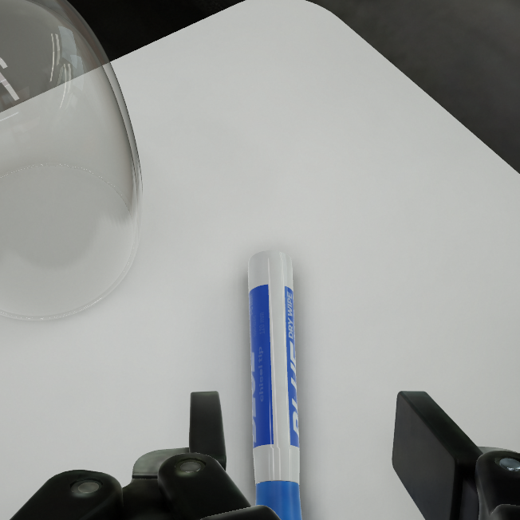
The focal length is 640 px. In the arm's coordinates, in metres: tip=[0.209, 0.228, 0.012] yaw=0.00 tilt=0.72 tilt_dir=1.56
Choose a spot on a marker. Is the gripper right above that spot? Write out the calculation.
Marker: at (270, 308)
Where the gripper would land: (273, 471)
Error right in the image: about 0.002 m
Error up in the image: about 0.063 m
Image right, in the arm's axes = (cos(yaw), sin(yaw)) = (cos(0.00), sin(0.00)) = (1.000, 0.000)
Image up, in the arm's axes = (-sin(yaw), cos(yaw)) = (0.000, 1.000)
Move = error right * image right + error up * image up = 0.002 * (1.000, 0.000) + 0.063 * (0.000, 1.000) = (0.002, 0.063) m
Goal = tip + move = (0.209, 0.228) + (0.002, 0.063) = (0.211, 0.291) m
Distance to move = sqrt(0.002^2 + 0.063^2) = 0.063 m
Lined up (within 0.02 m)? 0.063 >= 0.02, so no
